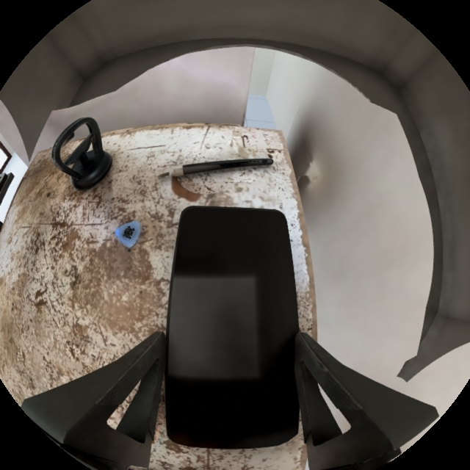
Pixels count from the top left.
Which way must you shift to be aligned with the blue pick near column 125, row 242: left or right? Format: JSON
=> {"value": "left"}
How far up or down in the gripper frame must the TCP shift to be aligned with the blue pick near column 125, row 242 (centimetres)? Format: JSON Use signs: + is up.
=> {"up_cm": 3.3}
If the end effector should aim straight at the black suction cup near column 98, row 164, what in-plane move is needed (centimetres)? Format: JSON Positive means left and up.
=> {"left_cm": 13.8, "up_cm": 10.2}
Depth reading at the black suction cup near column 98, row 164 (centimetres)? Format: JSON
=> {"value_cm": 15.2}
